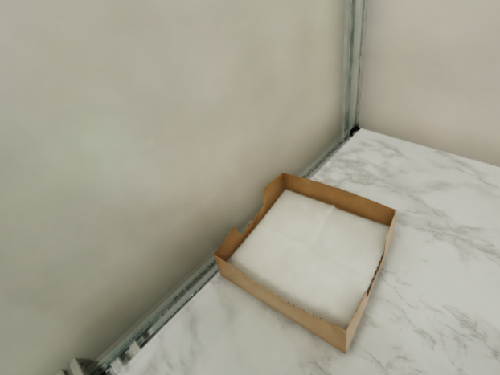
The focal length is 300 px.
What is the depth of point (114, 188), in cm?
38.3
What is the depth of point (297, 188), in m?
0.576
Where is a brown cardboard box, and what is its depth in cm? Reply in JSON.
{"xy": [270, 197], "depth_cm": 56.6}
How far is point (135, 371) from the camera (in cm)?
39.7
